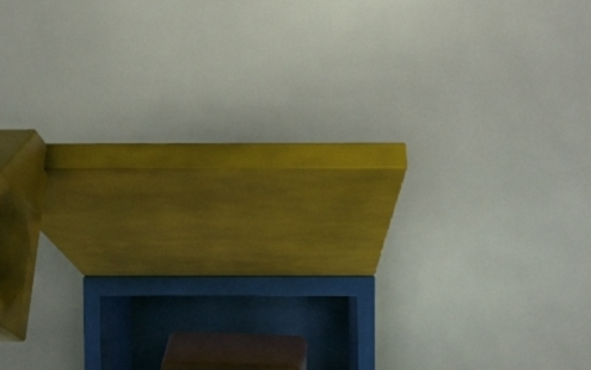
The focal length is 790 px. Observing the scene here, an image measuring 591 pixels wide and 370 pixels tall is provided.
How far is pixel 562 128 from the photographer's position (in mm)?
138

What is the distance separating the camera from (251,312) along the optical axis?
0.450 ft

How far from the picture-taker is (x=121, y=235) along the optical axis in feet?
0.326

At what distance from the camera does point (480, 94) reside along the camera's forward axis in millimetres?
138

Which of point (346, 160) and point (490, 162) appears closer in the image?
point (346, 160)

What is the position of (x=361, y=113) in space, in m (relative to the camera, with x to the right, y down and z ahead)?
(0.011, -0.012, 0.139)

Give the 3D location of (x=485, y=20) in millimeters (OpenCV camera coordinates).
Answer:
(33, -28, 137)

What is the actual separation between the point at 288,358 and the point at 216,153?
39mm

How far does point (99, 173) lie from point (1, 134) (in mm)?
10

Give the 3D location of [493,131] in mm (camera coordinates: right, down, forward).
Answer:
(35, -9, 138)

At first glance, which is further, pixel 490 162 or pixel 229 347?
pixel 490 162

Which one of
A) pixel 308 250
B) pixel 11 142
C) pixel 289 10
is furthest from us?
pixel 289 10

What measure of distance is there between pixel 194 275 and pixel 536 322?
0.207ft

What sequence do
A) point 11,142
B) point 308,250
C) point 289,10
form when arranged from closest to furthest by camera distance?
point 11,142 < point 308,250 < point 289,10

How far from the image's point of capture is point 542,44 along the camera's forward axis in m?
0.138

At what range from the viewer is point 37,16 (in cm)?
13.8

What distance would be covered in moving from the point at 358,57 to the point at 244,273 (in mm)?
46

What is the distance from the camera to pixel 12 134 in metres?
0.077

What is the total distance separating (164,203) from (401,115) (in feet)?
0.202

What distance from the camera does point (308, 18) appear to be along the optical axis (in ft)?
0.452

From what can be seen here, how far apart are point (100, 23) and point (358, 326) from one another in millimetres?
69

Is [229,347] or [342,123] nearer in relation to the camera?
[229,347]

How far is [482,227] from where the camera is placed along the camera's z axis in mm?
139
